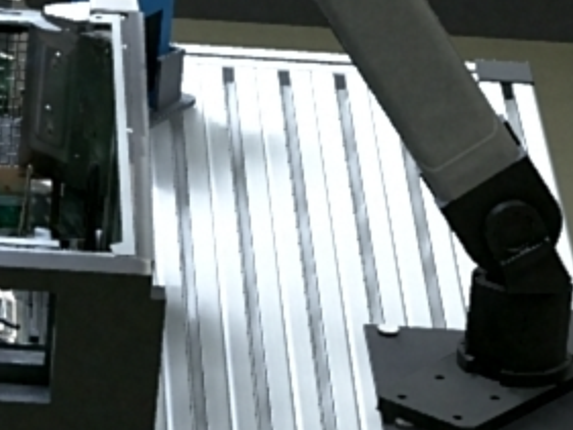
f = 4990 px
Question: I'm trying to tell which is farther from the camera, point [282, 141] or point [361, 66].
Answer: point [282, 141]

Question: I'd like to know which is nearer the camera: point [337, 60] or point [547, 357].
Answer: point [547, 357]

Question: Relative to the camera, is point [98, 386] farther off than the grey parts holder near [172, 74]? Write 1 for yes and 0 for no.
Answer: 0

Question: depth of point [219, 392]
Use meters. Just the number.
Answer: 2.99

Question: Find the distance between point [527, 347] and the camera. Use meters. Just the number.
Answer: 2.99

